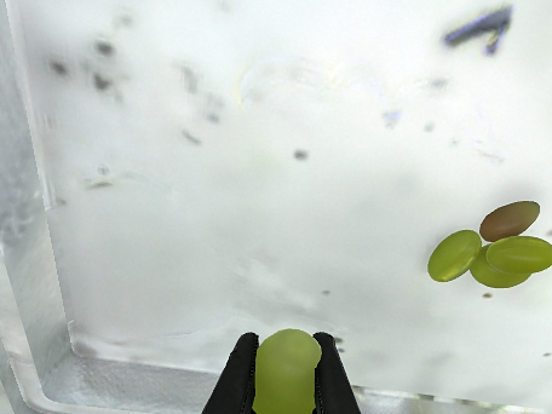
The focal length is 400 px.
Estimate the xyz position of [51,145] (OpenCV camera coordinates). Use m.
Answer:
(-0.084, -0.023, 0.157)

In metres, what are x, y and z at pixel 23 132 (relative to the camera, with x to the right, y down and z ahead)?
(-0.088, -0.026, 0.147)

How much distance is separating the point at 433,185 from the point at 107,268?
15.4 centimetres

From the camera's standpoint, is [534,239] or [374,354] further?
[374,354]

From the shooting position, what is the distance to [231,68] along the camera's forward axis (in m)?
0.135

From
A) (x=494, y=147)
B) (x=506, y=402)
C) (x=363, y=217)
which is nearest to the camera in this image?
(x=494, y=147)

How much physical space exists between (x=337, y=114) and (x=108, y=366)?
195 mm

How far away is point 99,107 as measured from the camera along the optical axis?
0.147 metres

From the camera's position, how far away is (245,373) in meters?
0.091

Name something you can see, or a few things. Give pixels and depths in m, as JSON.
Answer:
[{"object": "loose grape", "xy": [539, 256], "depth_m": 0.145}, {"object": "stray grape", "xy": [525, 212], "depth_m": 0.158}]

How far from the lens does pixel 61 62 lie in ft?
0.452

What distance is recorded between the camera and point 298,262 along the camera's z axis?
0.615ft

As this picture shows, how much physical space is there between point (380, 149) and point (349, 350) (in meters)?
0.131

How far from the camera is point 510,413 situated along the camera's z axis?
0.840 ft

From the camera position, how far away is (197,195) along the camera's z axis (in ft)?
0.549

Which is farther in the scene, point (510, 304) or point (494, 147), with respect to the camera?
point (510, 304)

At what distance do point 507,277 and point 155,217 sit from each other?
5.91 inches

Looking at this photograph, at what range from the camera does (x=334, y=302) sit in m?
0.203
